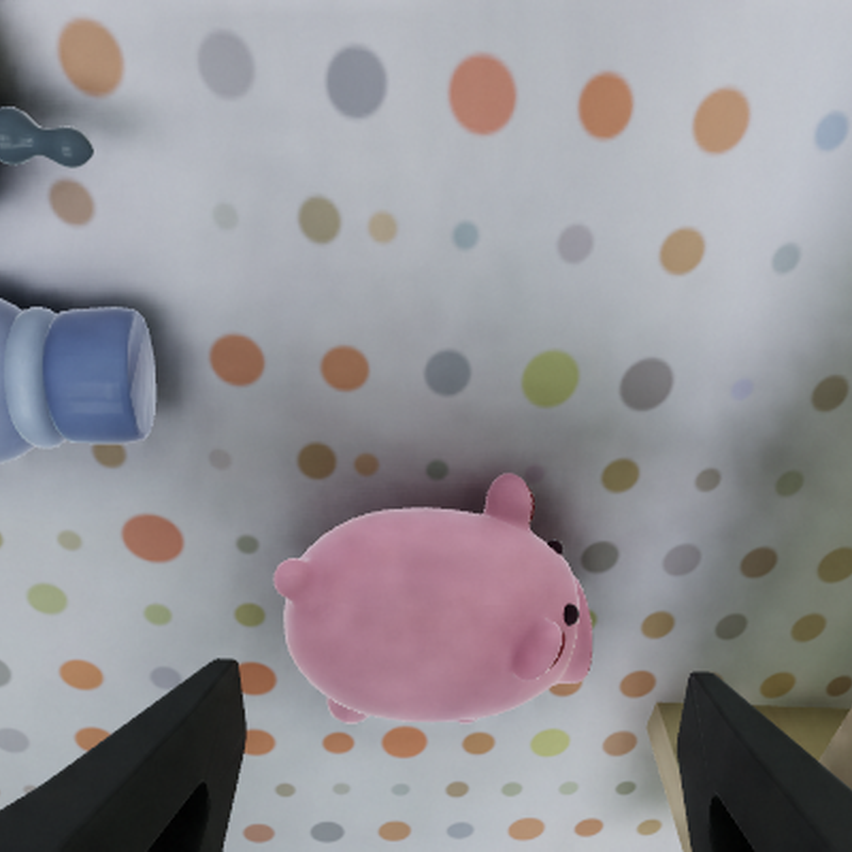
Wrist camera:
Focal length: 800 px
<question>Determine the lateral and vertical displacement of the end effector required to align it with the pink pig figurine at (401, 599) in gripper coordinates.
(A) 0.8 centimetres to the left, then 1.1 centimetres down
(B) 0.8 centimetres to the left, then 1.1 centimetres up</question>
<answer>(B)</answer>
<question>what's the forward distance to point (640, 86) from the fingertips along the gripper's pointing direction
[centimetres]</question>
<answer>2.8 centimetres</answer>
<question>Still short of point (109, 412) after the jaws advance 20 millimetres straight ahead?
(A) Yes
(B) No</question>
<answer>(B)</answer>
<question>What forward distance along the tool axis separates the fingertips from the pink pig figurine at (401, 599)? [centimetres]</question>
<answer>0.7 centimetres</answer>
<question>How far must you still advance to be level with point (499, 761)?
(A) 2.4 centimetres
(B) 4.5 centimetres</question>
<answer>(B)</answer>
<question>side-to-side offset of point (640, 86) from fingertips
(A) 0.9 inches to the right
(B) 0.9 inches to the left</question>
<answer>(A)</answer>
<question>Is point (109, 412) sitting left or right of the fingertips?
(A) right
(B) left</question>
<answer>(B)</answer>
